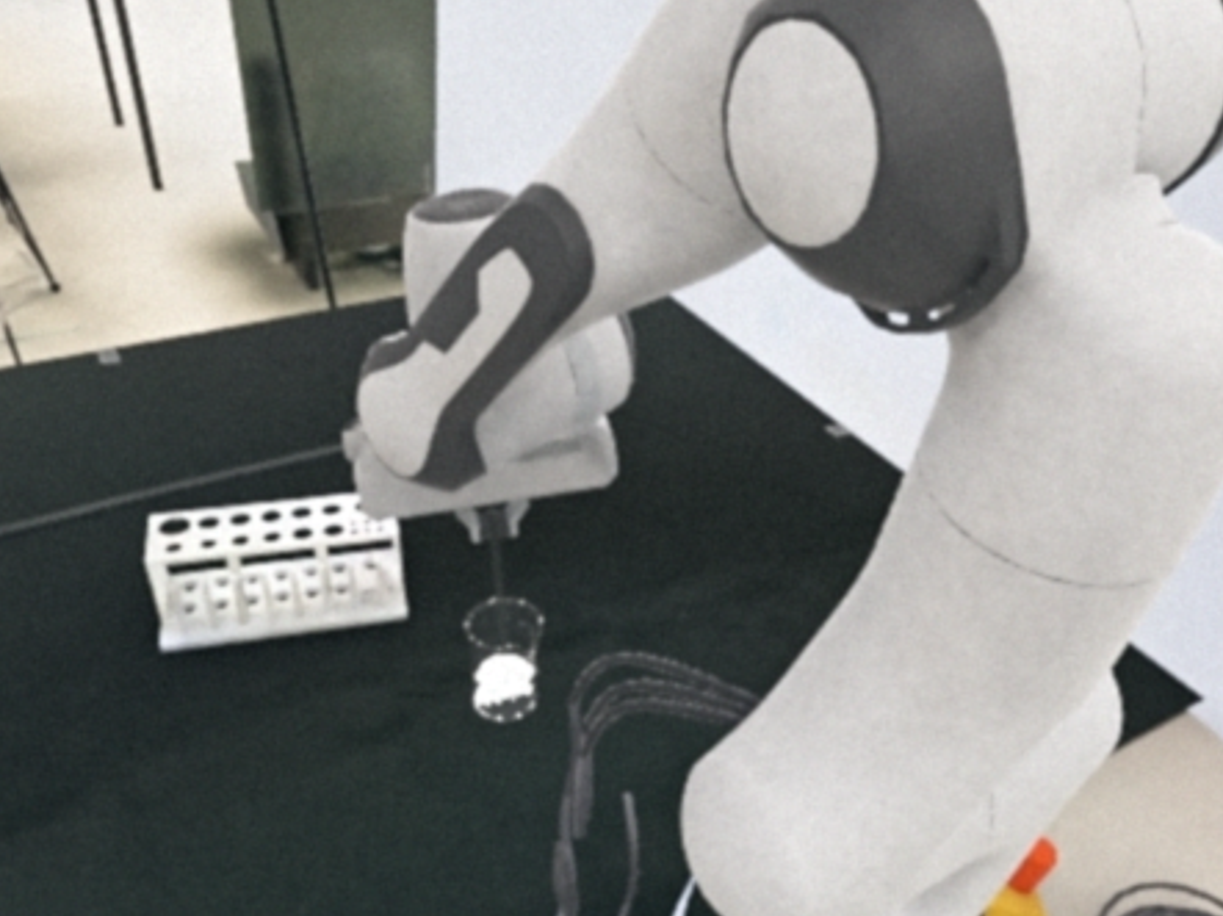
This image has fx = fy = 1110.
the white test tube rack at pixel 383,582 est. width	13 centimetres
